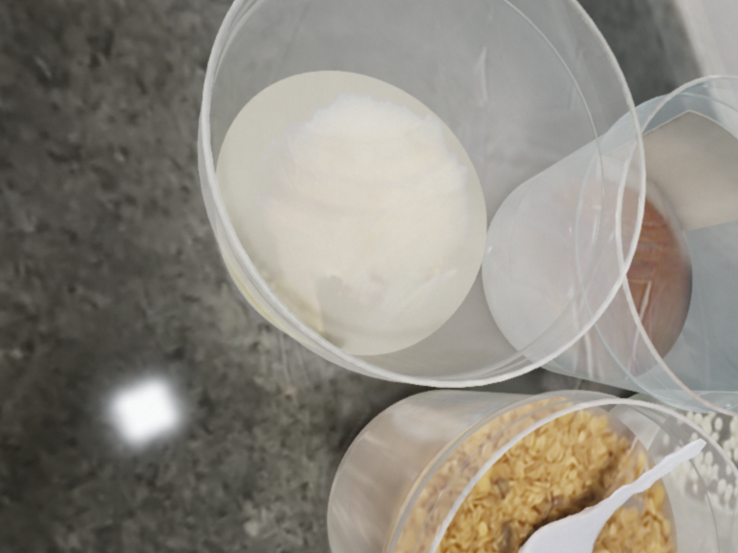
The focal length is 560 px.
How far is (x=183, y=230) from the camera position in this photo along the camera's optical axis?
335 millimetres

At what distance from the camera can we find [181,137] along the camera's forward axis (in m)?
0.34

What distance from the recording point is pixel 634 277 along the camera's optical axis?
0.38 meters

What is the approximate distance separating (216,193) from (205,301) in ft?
0.56

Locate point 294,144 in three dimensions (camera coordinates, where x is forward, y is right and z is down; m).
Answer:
(0.289, -0.037, -0.067)

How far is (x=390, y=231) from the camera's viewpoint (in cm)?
30.2

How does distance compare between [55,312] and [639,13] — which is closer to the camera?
[55,312]

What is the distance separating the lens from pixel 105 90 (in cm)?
33.0

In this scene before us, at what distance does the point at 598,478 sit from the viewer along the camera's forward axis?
0.26 m

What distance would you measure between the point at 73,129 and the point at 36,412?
15.3 centimetres

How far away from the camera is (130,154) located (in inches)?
13.03

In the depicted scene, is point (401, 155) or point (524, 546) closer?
point (524, 546)

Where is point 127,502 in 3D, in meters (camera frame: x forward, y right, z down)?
(0.314, -0.131, 0.124)

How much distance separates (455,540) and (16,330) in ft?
0.81

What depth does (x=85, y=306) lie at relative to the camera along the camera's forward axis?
317mm

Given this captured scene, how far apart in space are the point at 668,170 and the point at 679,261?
6.7 cm

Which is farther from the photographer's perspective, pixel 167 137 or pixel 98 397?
pixel 167 137
